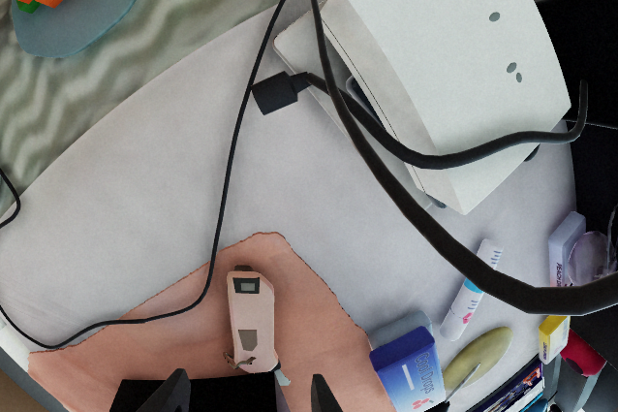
**Which direction along the image's vertical axis must the gripper shift to point at pixel (x=512, y=156)?**
Up.

**what's the in-plane offset to pixel (x=29, y=265) from the tool tip's line**
Left by 15.1 cm / up by 0.8 cm.

**How far is pixel (x=467, y=123) displaced vertically from the end effector's aim, in the end effector frame?**
Up by 9.8 cm.

**Which way is the white tube at (x=464, y=312), left or right of the gripper jaws?**
Right.

**Which way is pixel (x=467, y=123) from the gripper, left or right?**
Right.

**What is the projected distance from the fingertips to the white tube at (x=464, y=312) along the approach direction?**
4.5 cm.

